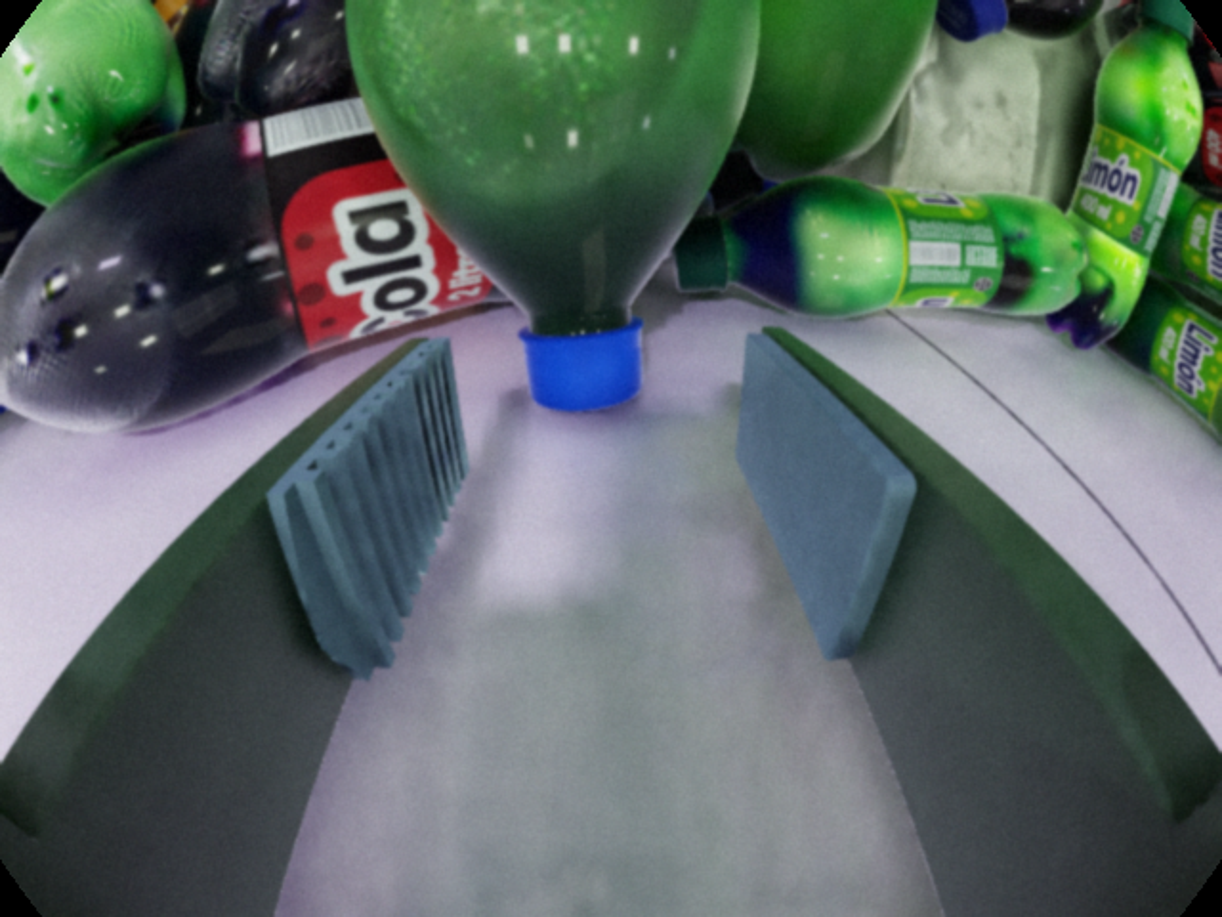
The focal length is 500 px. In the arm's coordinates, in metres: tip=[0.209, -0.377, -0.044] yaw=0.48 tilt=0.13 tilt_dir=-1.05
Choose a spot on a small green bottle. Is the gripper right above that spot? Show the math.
Small green bottle: at (1014, 247)
Where the gripper would land: (596, 320)
Offset right in the image ≈ 0.165 m
Offset up in the image ≈ 0.021 m
Image right, in the arm's axes = (cos(yaw), sin(yaw)) = (cos(0.48), sin(0.48)) = (0.887, 0.462)
Image up, in the arm's axes = (-sin(yaw), cos(yaw)) = (-0.462, 0.887)
Move = offset right × image right + offset up × image up = 0.165 × (0.887, 0.462) + 0.021 × (-0.462, 0.887) = (0.137, 0.095) m
New position = tip + move = (0.209, -0.377) + (0.137, 0.095) = (0.346, -0.282) m
Distance to move = √(0.137² + 0.095²) = 0.167 m
Lined up (within 0.02 m)? 0.167 ≥ 0.02, so no
